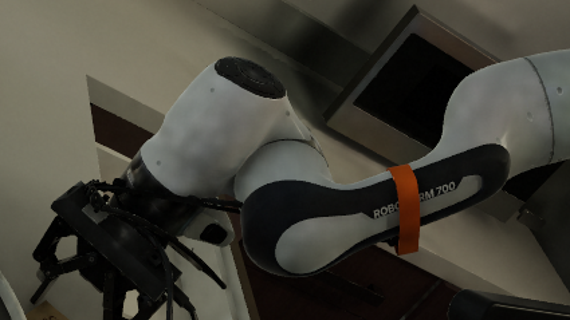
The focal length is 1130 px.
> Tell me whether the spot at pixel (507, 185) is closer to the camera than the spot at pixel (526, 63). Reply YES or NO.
NO.
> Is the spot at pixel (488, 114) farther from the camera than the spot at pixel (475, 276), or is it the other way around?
the spot at pixel (475, 276)
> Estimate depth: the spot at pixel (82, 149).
I'd say 5.0ft.
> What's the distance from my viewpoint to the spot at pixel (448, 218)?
I'd say 7.5ft.
